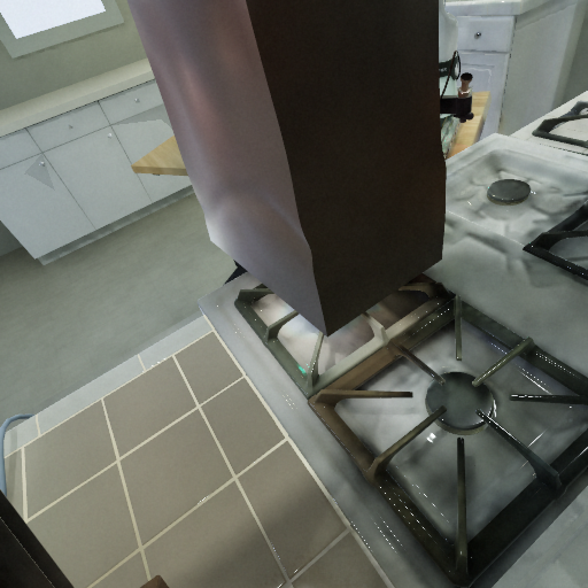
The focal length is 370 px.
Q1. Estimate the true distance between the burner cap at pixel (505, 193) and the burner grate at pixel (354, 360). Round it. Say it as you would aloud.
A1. Forty-six centimetres.

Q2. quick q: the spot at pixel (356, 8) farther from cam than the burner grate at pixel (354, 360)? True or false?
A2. False.

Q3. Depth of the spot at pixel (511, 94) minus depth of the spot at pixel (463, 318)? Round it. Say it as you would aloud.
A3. One hundred forty-five centimetres.

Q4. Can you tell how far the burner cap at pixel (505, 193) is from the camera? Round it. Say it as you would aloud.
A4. Sixty-eight centimetres.

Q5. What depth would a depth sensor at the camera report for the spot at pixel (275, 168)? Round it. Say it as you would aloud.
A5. Thirty-five centimetres.

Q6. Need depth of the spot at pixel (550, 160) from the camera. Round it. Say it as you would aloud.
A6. Seventy-three centimetres.

